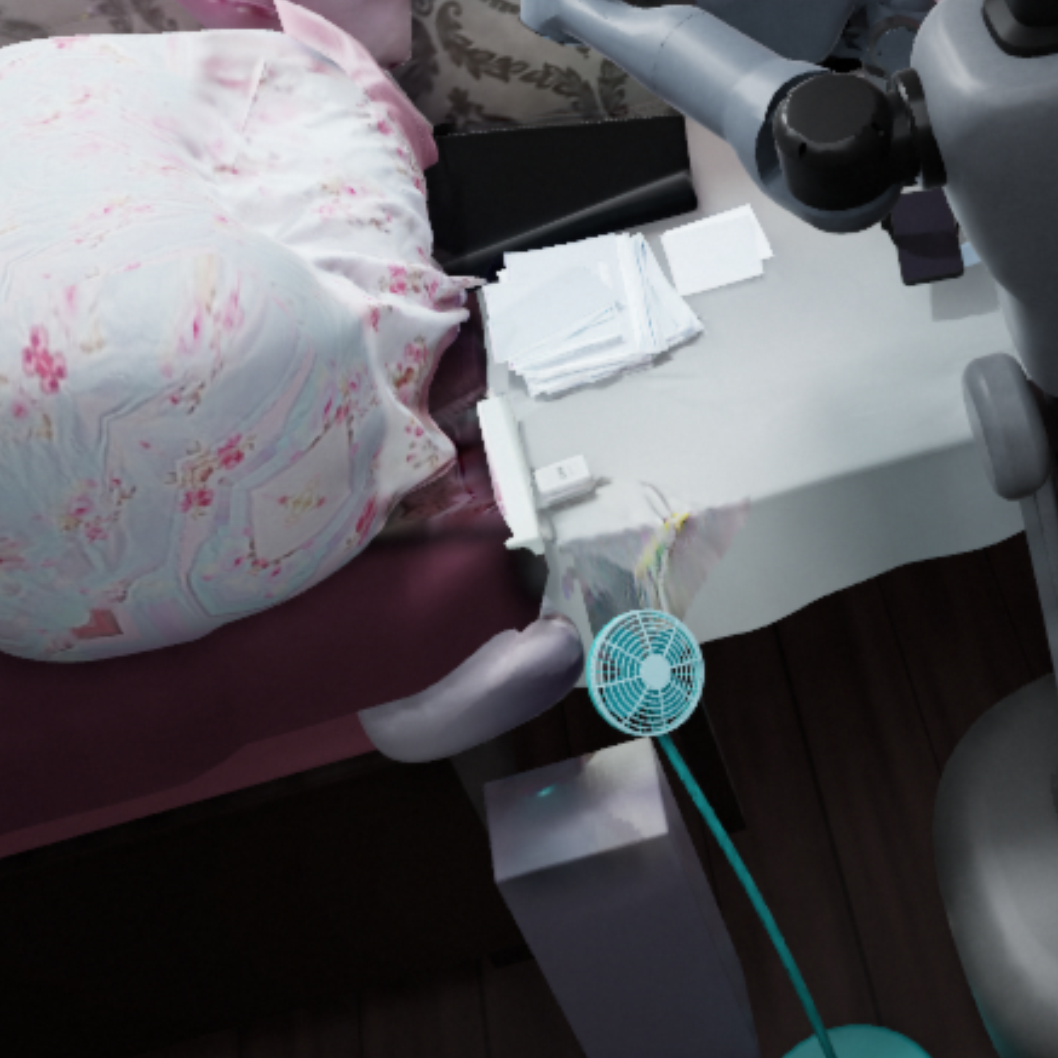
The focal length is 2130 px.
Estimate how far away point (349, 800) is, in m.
2.398
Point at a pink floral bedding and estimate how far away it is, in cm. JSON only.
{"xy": [248, 308], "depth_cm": 204.5}
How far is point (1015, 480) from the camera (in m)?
2.012
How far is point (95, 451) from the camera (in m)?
2.011
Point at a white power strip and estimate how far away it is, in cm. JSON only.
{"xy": [490, 420], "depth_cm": 233.5}
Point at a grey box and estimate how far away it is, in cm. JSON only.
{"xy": [584, 875], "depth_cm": 225.0}
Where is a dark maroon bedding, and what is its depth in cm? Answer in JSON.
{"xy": [262, 688], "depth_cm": 216.8}
